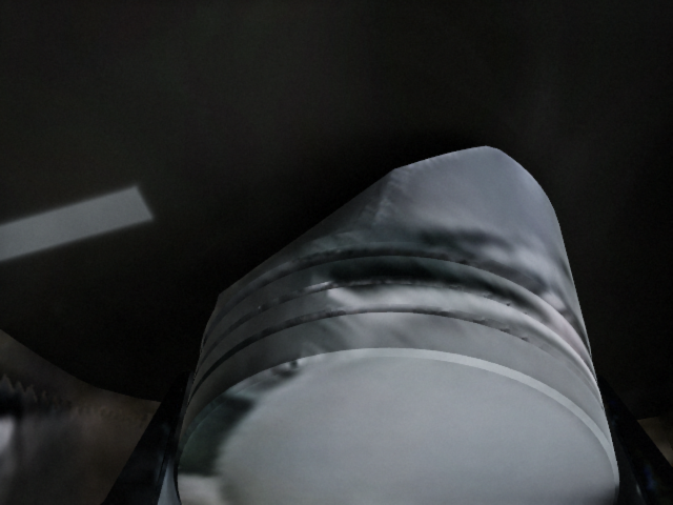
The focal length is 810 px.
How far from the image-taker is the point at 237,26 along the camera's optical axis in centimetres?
13.2

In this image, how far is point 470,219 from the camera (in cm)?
11.6

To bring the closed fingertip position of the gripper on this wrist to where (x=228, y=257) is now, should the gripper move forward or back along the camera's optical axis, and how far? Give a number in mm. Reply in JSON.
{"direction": "forward", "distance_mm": 27}

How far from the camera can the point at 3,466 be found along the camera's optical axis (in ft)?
0.524

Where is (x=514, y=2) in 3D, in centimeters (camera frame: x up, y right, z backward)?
(4.0, 2.8, -13.0)

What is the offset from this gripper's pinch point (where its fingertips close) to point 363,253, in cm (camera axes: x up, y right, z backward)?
(1.9, -0.5, 2.2)

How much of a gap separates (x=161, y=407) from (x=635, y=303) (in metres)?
0.101

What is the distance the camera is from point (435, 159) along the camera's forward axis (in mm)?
126

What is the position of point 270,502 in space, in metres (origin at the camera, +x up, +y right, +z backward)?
(-0.036, -0.009, -0.117)

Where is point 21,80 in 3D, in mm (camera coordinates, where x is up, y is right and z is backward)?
(29, -54, -138)

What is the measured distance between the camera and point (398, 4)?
13.0 centimetres

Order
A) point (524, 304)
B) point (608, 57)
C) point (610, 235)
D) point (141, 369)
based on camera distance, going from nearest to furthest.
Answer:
point (524, 304) → point (608, 57) → point (610, 235) → point (141, 369)

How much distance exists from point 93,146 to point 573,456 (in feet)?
0.316

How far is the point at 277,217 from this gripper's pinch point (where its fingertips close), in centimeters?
3.9

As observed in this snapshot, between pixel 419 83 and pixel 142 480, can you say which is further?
pixel 419 83

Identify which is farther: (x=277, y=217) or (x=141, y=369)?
(x=141, y=369)

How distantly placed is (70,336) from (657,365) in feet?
0.421

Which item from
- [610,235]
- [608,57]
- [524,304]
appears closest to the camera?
[524,304]

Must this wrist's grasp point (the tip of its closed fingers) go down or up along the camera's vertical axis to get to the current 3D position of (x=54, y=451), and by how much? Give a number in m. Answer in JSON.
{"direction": "down", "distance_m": 0.022}

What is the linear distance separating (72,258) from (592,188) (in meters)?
0.102

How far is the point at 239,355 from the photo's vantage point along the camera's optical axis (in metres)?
0.105

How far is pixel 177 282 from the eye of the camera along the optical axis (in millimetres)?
165

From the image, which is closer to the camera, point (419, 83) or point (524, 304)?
point (524, 304)

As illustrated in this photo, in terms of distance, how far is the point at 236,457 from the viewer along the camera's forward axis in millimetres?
110

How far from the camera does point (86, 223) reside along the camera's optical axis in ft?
0.512

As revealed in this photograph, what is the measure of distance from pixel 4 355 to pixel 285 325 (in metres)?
0.093

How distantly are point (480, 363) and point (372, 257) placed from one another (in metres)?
0.021
